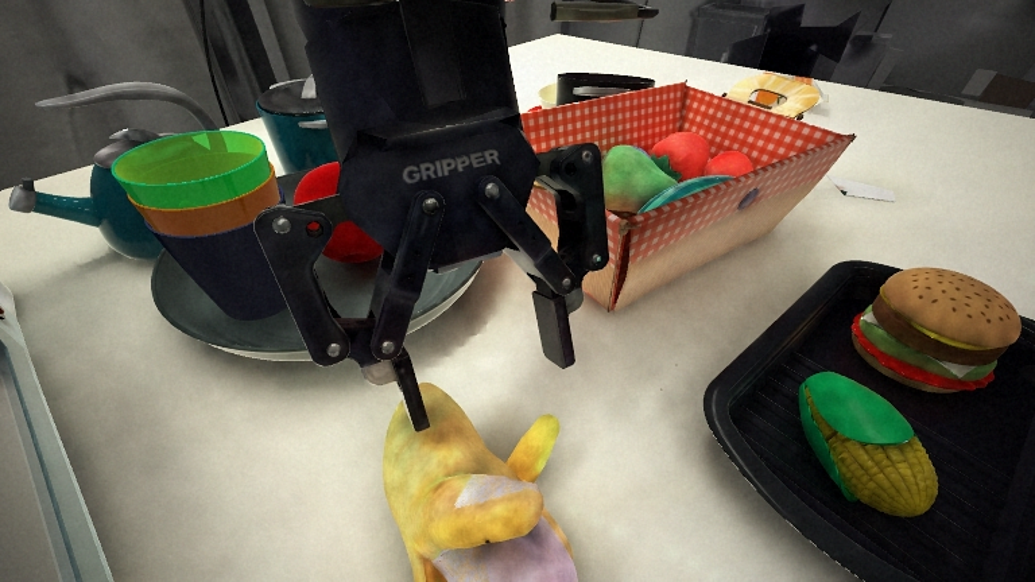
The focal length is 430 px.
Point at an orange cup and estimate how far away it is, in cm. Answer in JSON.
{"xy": [229, 212], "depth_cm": 24.7}
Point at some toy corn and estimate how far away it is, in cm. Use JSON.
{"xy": [833, 411], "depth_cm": 22.6}
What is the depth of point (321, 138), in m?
0.425
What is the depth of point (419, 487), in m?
0.182
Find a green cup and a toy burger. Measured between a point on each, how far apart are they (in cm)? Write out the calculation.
Green cup: pixel (214, 170), depth ~ 29.2 cm
Toy burger: pixel (968, 325), depth ~ 24.4 cm
Difference across the image ~ 47.4 cm
Depth difference = 29.2 - 24.4 = 4.8 cm
Distance = sqrt(difference across the image**2 + depth difference**2) = sqrt(47.4**2 + 4.8**2) = 47.6 cm
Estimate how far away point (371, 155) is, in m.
0.152
